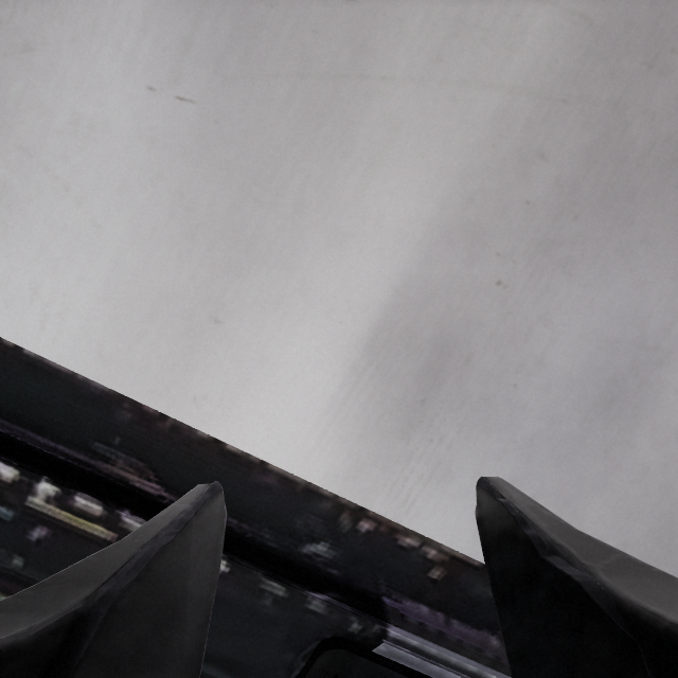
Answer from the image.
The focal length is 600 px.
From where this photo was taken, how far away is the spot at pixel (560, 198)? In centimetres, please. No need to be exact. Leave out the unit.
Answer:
21
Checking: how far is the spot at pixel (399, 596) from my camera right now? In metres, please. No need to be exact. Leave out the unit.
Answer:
0.27
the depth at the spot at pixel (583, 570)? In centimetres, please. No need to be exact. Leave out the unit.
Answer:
9
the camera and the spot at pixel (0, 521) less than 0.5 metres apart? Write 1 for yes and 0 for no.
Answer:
1
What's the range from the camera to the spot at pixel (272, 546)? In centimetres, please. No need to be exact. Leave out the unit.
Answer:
26
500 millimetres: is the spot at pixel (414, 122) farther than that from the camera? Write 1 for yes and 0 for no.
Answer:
0
